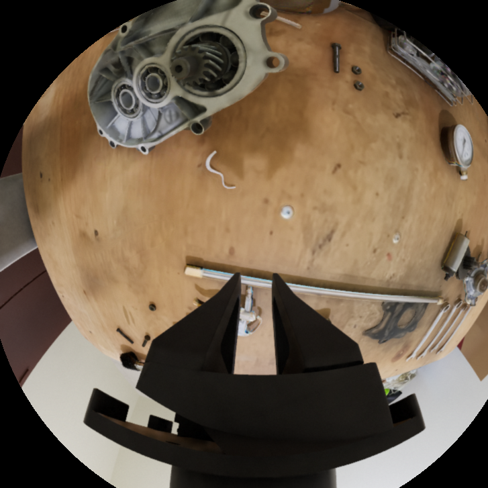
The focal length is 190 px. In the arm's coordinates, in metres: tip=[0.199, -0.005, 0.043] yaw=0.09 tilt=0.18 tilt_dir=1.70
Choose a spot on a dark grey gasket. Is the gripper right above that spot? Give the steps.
Dark grey gasket: pixel (392, 331)
Going straight down, the gripper lands at: (258, 240)
Offset right in the image ≈ 0.239 m
Offset up in the image ≈ -0.156 m
Image right, in the arm's axes = (cos(yaw), sin(yaw)) = (cos(0.09), sin(0.09)) = (0.996, 0.090)
Image up, in the arm's axes = (-sin(yaw), cos(yaw)) = (-0.090, 0.996)
Move = offset right * image right + offset up * image up = 0.239 * (0.996, 0.090) + (-0.156) * (-0.090, 0.996) = (0.252, -0.134) m
New position = tip + move = (0.199, -0.005) + (0.252, -0.134) = (0.451, -0.139) m
Length of the move = sqrt(0.252^2 + (-0.134)^2) = 0.285 m
Lined up (within 0.02 m)? 0.285 >= 0.02, so no
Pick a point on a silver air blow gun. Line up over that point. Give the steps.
Silver air blow gun: pixel (249, 314)
Going straight down, the gripper lands at: (258, 240)
Offset right in the image ≈ -0.010 m
Offset up in the image ≈ -0.084 m
Image right, in the arm's axes = (cos(yaw), sin(yaw)) = (cos(0.09), sin(0.09)) = (0.996, 0.090)
Image up, in the arm's axes = (-sin(yaw), cos(yaw)) = (-0.090, 0.996)
Move = offset right * image right + offset up * image up = -0.010 * (0.996, 0.090) + (-0.084) * (-0.090, 0.996) = (-0.002, -0.085) m
New position = tip + move = (0.199, -0.005) + (-0.002, -0.085) = (0.197, -0.090) m
Length of the move = sqrt((-0.002)^2 + (-0.085)^2) = 0.085 m
Lined up already (within 0.02 m)? 0.085 >= 0.02, so no
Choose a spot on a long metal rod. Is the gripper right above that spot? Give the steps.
Long metal rod: pixel (360, 295)
Going straight down, the gripper lands at: (258, 240)
Offset right in the image ≈ 0.128 m
Offset up in the image ≈ -0.063 m
Image right, in the arm's axes = (cos(yaw), sin(yaw)) = (cos(0.09), sin(0.09)) = (0.996, 0.090)
Image up, in the arm's axes = (-sin(yaw), cos(yaw)) = (-0.090, 0.996)
Move = offset right * image right + offset up * image up = 0.128 * (0.996, 0.090) + (-0.063) * (-0.090, 0.996) = (0.133, -0.051) m
New position = tip + move = (0.199, -0.005) + (0.133, -0.051) = (0.332, -0.056) m
Length of the move = sqrt(0.133^2 + (-0.051)^2) = 0.142 m
Lined up (within 0.02 m)? 0.142 >= 0.02, so no
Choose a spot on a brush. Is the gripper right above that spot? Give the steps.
Brush: pixel (129, 361)
Going straight down, the gripper lands at: (258, 240)
Offset right in the image ≈ -0.256 m
Offset up in the image ≈ -0.242 m
Image right, in the arm's axes = (cos(yaw), sin(yaw)) = (cos(0.09), sin(0.09)) = (0.996, 0.090)
Image up, in the arm's axes = (-sin(yaw), cos(yaw)) = (-0.090, 0.996)
Move = offset right * image right + offset up * image up = -0.256 * (0.996, 0.090) + (-0.242) * (-0.090, 0.996) = (-0.233, -0.264) m
New position = tip + move = (0.199, -0.005) + (-0.233, -0.264) = (-0.034, -0.269) m
Length of the move = sqrt((-0.233)^2 + (-0.264)^2) = 0.352 m
Lined up (within 0.02 m)? 0.352 >= 0.02, so no
